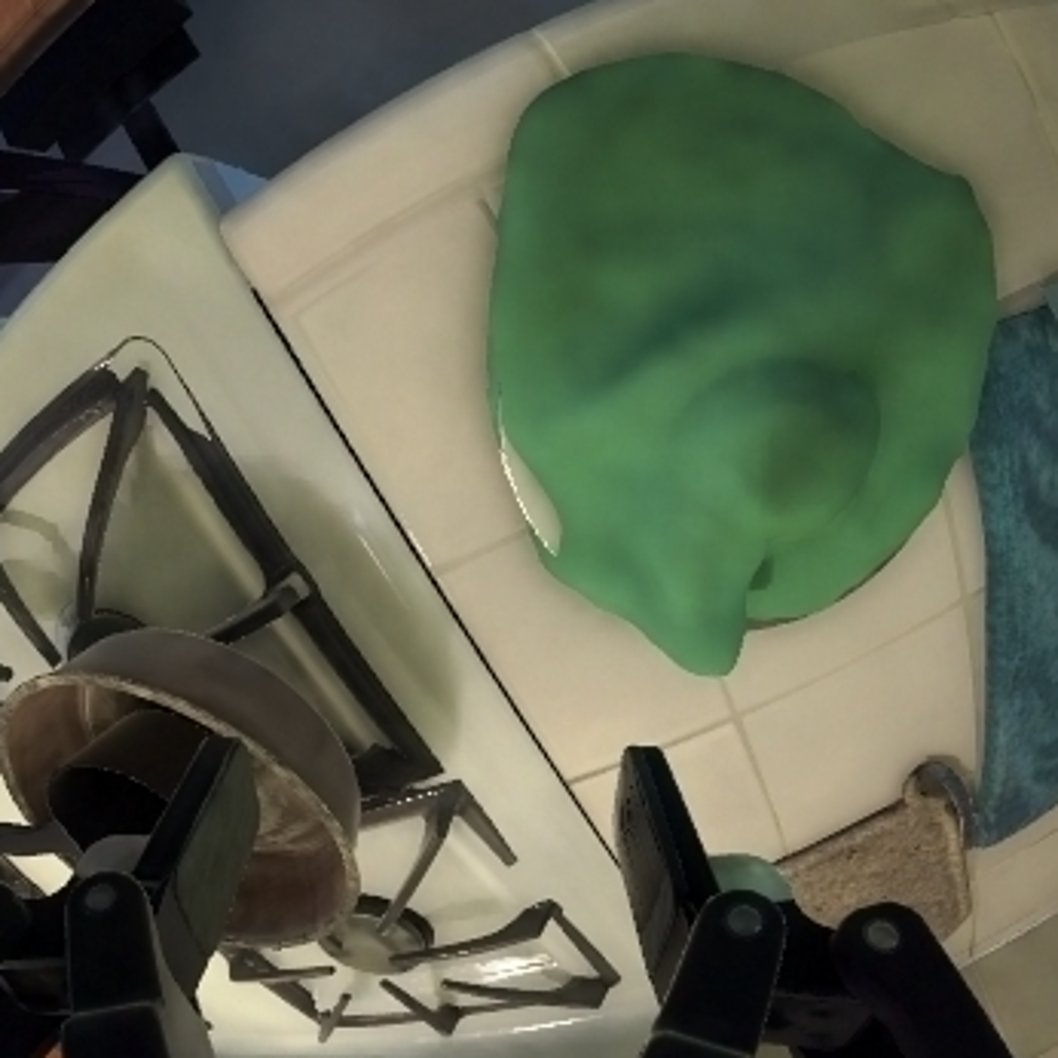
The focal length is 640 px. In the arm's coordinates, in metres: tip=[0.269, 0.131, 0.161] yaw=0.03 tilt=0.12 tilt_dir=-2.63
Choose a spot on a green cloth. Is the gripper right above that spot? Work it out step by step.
Green cloth: at (741, 255)
Where the gripper would land: (483, 542)
Offset right in the image ≈ 0.072 m
Offset up in the image ≈ 0.100 m
Image right, in the arm's axes = (cos(yaw), sin(yaw)) = (cos(0.03), sin(0.03)) = (1.000, 0.030)
Image up, in the arm's axes = (-sin(yaw), cos(yaw)) = (-0.030, 1.000)
Move = offset right × image right + offset up × image up = 0.072 × (1.000, 0.030) + 0.100 × (-0.030, 1.000) = (0.069, 0.102) m
Goal = tip + move = (0.269, 0.131) + (0.069, 0.102) = (0.338, 0.233) m
Distance to move = √(0.069² + 0.102²) = 0.123 m
Lined up (within 0.02 m)? 0.123 ≥ 0.02, so no
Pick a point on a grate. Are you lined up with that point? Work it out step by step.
Grate: at (597, 989)
Where the gripper would land: (483, 542)
Offset right in the image ≈ 0.078 m
Offset up in the image ≈ -0.309 m
Image right, in the arm's axes = (cos(yaw), sin(yaw)) = (cos(0.03), sin(0.03)) = (1.000, 0.030)
Image up, in the arm's axes = (-sin(yaw), cos(yaw)) = (-0.030, 1.000)
Move = offset right × image right + offset up × image up = 0.078 × (1.000, 0.030) + (-0.309) × (-0.030, 1.000) = (0.087, -0.307) m
Goal = tip + move = (0.269, 0.131) + (0.087, -0.307) = (0.356, -0.176) m
Distance to move = √(0.087² + (-0.307)²) = 0.319 m
Lined up (within 0.02 m)? 0.319 ≥ 0.02, so no
